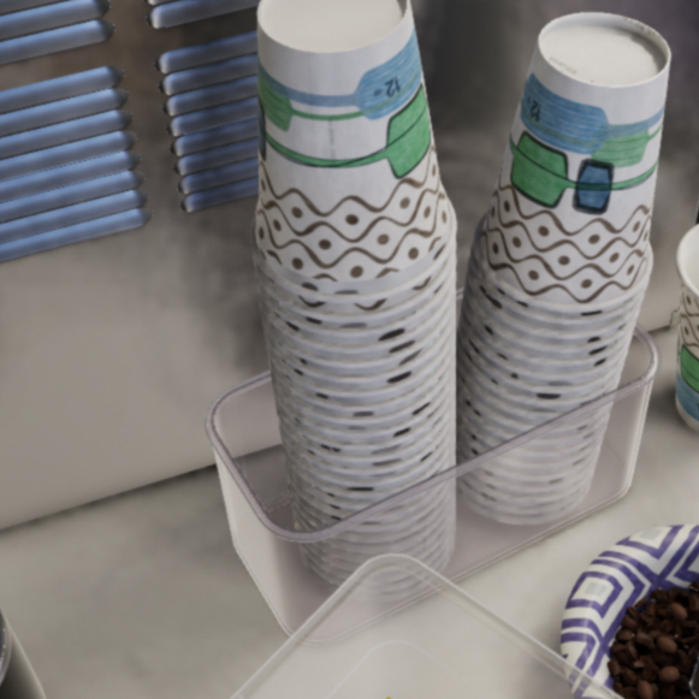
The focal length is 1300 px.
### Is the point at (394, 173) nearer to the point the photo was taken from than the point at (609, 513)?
Yep.

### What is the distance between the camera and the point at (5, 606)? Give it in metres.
0.713

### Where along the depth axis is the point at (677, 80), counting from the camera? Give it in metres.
0.685

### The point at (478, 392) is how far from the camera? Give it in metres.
0.673

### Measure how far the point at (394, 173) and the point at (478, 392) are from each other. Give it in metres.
0.200

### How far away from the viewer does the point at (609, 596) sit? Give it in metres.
0.664

